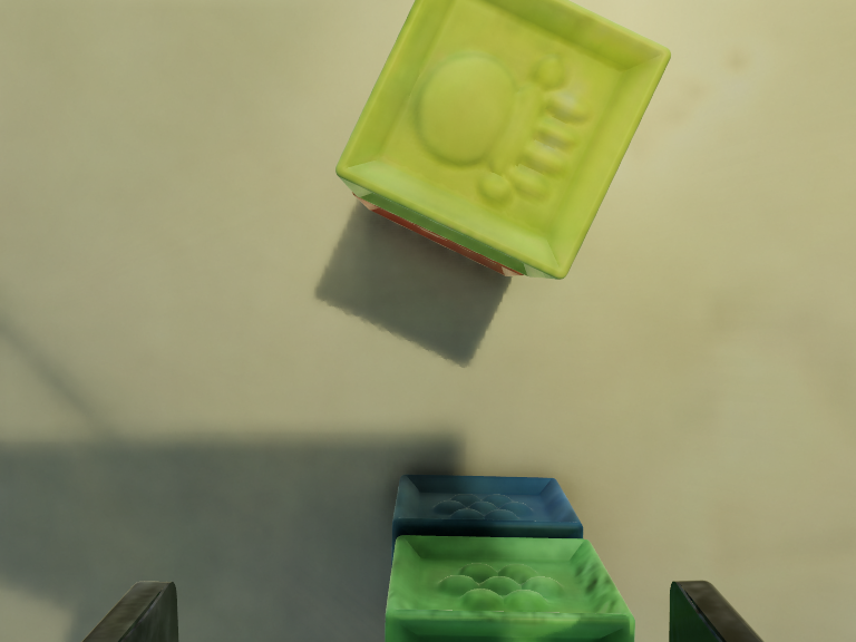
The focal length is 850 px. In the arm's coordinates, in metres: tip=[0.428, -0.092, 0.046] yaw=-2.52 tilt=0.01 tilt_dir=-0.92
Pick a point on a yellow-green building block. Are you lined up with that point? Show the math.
Yellow-green building block: pixel (535, 171)
Going straight down, the gripper lands at: (425, 453)
Offset right in the image ≈ 0.025 m
Offset up in the image ≈ 0.086 m
Image right, in the arm's axes = (cos(yaw), sin(yaw)) = (cos(-2.52), sin(-2.52)) = (-0.813, -0.582)
Image up, in the arm's axes = (-sin(yaw), cos(yaw)) = (0.582, -0.813)
Move = offset right × image right + offset up × image up = 0.025 × (-0.813, -0.582) + 0.086 × (0.582, -0.813) = (0.030, -0.084) m
Target = tip + move = (0.428, -0.092) + (0.030, -0.084) = (0.458, -0.176) m
Length of the move = √(0.030² + (-0.084)²) = 0.089 m
Lined up (within 0.02 m)? 0.089 ≥ 0.02, so no
